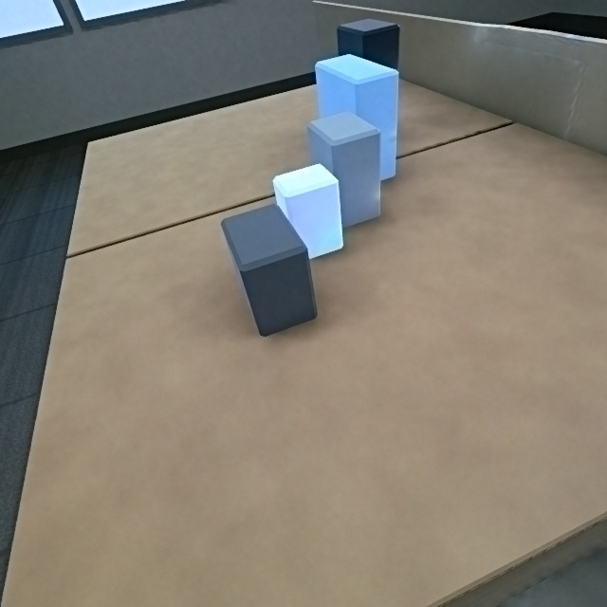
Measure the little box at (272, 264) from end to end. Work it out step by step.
Physical span ≈ 5.9 cm
Opposite edges: (254, 209), (293, 326)
Apparent span = √((293 - 254)² + (326 - 209)²) = 123 px
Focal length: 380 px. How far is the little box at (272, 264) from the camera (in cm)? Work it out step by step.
Depth = focal length · physical span / apparent span = 380 · 5.9 / 123 = 18.2 cm
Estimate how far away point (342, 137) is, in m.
0.204
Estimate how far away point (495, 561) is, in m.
0.108
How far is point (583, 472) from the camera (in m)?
0.121
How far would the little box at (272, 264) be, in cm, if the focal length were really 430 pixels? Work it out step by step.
Depth = focal length · physical span / apparent span = 430 · 5.9 / 123 = 20.6 cm
